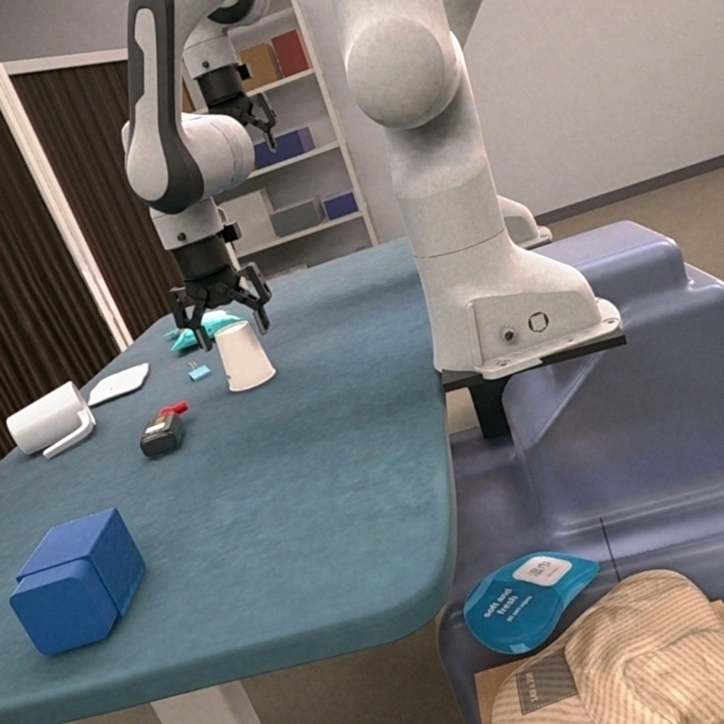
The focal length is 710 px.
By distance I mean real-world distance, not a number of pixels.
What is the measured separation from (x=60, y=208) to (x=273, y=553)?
1.581 meters

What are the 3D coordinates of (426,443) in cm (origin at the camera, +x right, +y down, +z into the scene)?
(6.4, 8.0, 69.5)

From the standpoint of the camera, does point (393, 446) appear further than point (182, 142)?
No

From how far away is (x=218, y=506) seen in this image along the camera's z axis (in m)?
0.719

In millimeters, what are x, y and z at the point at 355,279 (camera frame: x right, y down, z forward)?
(-13, -176, 1510)

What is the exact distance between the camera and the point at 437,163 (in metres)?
0.758

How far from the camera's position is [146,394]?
1.208 meters

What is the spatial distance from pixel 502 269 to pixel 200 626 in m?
0.476

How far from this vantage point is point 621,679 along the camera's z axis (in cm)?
74.5

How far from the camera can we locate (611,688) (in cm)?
74.0

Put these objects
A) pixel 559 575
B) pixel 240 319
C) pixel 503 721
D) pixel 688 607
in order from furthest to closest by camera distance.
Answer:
1. pixel 240 319
2. pixel 559 575
3. pixel 688 607
4. pixel 503 721

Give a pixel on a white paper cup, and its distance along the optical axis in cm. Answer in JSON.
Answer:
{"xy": [241, 336], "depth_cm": 103.4}

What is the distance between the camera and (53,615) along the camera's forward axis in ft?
1.814

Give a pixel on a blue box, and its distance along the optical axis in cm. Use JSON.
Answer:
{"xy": [89, 577], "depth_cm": 55.6}

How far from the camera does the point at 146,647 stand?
53.7 centimetres

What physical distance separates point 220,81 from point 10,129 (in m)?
0.873

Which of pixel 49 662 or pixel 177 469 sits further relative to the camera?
pixel 177 469

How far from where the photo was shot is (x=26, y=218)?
182.4cm

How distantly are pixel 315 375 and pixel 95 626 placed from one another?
0.505 meters

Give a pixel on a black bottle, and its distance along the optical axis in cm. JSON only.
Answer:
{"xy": [160, 435], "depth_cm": 90.0}
